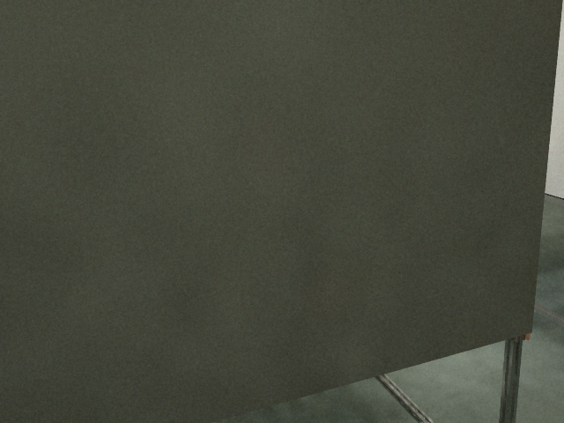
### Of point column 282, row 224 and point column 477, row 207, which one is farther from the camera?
Point column 477, row 207

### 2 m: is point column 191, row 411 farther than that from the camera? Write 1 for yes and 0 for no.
0

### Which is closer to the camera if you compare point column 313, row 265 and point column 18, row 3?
Point column 18, row 3

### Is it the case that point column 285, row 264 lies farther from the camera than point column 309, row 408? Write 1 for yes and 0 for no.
0

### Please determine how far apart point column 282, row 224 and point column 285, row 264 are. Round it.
0.08 m

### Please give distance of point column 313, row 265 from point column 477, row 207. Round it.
0.40 m

